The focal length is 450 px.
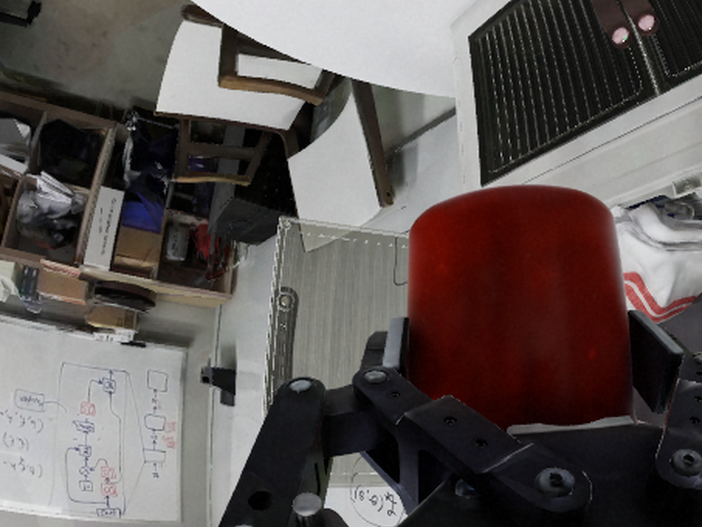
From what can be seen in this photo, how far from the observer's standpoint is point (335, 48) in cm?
57.1

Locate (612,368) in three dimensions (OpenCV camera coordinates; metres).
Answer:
(0.074, 0.031, 0.110)

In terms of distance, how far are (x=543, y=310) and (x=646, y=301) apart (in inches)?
10.76

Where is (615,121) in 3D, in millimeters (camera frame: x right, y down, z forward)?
(194, -105, 276)

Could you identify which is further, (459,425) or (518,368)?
(518,368)

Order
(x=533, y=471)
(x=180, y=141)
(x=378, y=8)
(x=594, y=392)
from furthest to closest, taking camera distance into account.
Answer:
(x=180, y=141) → (x=378, y=8) → (x=594, y=392) → (x=533, y=471)

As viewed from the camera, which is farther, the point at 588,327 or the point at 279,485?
the point at 588,327

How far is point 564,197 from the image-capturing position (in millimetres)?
121

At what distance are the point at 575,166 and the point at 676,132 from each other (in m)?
0.09

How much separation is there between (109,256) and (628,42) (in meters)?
1.84

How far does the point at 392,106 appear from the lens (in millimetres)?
1226

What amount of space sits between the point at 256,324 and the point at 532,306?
5.557 feet

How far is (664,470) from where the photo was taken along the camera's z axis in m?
0.06

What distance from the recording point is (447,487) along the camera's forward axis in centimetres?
7.3

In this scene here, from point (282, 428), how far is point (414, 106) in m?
1.15

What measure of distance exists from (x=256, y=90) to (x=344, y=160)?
0.37 m

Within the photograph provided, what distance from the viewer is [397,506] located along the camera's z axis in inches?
34.43

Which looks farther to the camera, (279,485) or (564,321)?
(564,321)

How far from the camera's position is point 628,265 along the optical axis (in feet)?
0.96

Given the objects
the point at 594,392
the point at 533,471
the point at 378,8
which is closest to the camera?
the point at 533,471

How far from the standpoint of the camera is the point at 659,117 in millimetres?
242

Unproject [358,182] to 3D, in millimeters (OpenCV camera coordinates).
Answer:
(19, -208, 1132)

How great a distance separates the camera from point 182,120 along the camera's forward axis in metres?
1.27
